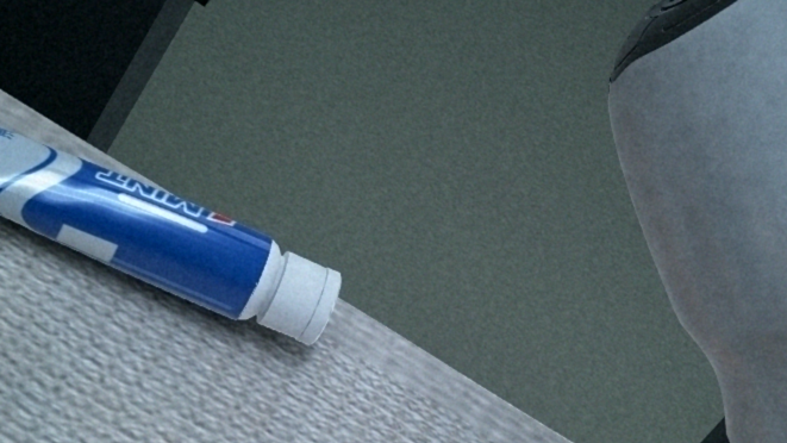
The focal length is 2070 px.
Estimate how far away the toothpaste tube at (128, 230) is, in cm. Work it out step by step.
True size ≈ 3.3 cm
Edge pixels: (113, 266), (148, 184)
Size in pixels = √((148 − 113)² + (266 − 184)²) = 89 px
Depth = focal length × true size / size in pixels = 2070 × 3.3 / 89 = 76.8 cm
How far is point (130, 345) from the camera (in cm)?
74.4
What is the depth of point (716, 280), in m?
0.554
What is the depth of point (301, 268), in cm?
76.7
